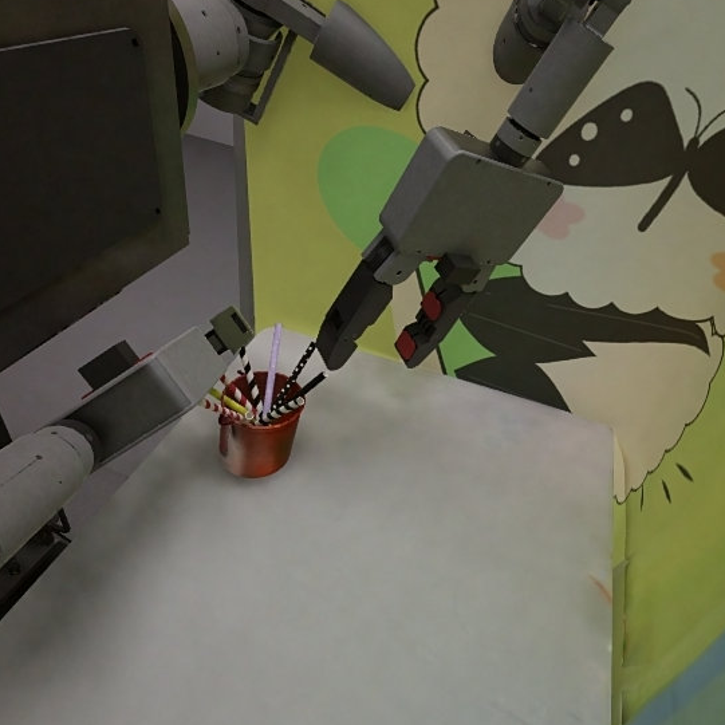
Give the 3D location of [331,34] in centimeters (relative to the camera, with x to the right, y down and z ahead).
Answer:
(-3.4, -36.8, 64.2)

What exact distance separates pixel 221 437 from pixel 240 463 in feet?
0.132

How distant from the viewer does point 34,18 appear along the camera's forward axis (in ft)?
1.146

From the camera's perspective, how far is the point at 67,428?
0.366 meters

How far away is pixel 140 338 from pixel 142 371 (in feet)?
6.006

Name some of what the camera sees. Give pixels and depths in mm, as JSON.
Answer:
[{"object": "red container", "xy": [240, 452], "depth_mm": 695}]

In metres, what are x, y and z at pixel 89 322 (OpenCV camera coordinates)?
(-1.014, -0.149, 2.114)

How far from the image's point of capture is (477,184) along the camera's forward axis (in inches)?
21.23

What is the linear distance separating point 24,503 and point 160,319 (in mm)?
1990

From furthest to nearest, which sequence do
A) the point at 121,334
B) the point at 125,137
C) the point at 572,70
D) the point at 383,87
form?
the point at 121,334 → the point at 383,87 → the point at 572,70 → the point at 125,137

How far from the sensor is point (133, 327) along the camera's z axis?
211.8 centimetres

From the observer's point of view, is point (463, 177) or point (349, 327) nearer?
point (463, 177)

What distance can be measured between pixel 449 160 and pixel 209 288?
2.006 metres

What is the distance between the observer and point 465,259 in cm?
61.1

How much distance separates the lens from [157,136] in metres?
0.481

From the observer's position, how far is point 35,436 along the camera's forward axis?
0.340 meters

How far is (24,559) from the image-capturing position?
2.940 ft

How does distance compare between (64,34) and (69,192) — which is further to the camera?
(69,192)
